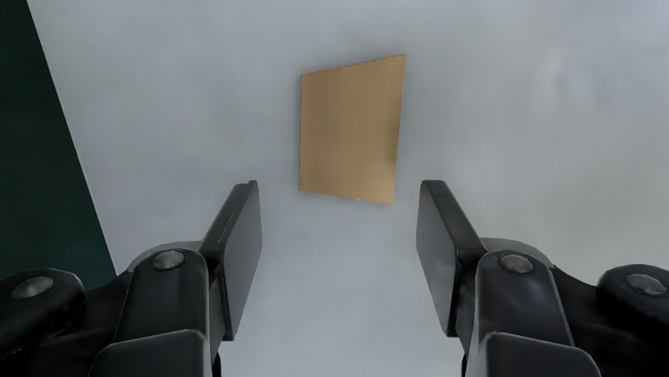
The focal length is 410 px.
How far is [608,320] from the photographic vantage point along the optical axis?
0.062 meters

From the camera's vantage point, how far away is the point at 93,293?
69 millimetres

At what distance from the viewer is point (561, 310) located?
5.7 cm

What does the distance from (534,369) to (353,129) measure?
0.097 meters

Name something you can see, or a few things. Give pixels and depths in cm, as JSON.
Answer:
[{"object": "tan rectangular card", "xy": [342, 96], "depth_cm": 12.6}]

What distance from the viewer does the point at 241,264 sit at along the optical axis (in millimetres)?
90

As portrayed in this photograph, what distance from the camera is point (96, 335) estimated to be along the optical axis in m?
0.062

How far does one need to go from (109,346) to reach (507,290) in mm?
53

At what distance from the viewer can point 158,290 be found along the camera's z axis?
2.40 inches

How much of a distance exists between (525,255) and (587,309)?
0.012m

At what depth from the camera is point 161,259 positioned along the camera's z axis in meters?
0.067

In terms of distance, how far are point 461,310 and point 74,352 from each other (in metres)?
0.065

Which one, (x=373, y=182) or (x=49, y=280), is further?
(x=373, y=182)

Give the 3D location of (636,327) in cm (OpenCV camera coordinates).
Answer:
(4.3, 2.0, 5.8)

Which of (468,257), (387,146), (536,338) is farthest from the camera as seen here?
(387,146)

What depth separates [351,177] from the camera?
0.138 metres

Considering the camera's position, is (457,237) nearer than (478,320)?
No

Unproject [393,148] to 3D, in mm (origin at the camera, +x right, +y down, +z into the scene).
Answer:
(20, -13, 133)
